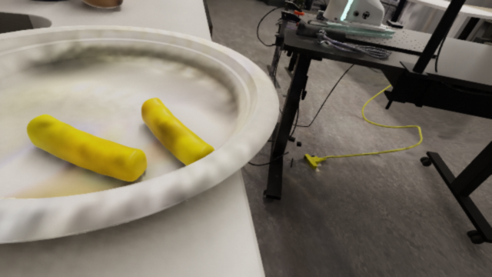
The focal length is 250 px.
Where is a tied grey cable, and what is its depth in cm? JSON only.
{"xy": [374, 51], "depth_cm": 71.9}
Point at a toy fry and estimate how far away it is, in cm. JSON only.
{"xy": [53, 133], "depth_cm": 10.2}
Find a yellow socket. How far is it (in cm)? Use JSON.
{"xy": [312, 163], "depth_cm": 141.3}
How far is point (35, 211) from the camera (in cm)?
6.5
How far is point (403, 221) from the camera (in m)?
1.214
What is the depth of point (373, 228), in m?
1.160
